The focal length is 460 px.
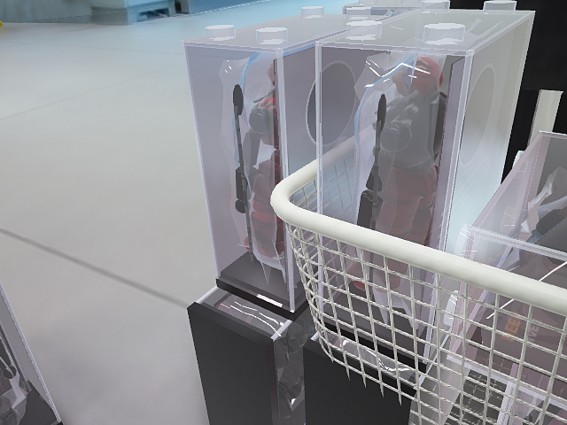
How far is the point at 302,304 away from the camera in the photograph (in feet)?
0.67

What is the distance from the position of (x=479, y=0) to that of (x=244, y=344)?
172 millimetres

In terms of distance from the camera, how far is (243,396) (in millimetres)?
220

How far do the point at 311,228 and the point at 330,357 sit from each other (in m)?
0.07

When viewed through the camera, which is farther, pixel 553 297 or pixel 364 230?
pixel 364 230

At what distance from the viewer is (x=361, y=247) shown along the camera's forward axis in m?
0.13

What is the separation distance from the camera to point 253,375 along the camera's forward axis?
20.6cm

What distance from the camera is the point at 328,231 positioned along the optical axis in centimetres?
13.3

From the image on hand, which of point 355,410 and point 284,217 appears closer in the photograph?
point 284,217

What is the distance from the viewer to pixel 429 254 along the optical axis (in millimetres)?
118

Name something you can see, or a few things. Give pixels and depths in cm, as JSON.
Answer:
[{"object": "white wire basket", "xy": [516, 289], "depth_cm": 10.6}]

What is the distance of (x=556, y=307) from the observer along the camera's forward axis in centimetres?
10.2

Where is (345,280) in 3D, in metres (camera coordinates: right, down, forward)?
(0.020, 0.021, 0.145)

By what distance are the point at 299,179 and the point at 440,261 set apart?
62 millimetres

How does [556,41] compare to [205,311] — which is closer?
[556,41]

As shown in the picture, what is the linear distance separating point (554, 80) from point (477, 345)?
121 millimetres

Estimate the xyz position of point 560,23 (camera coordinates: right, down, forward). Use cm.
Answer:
(10.5, -7.2, 17.6)

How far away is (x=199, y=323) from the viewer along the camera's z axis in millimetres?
214
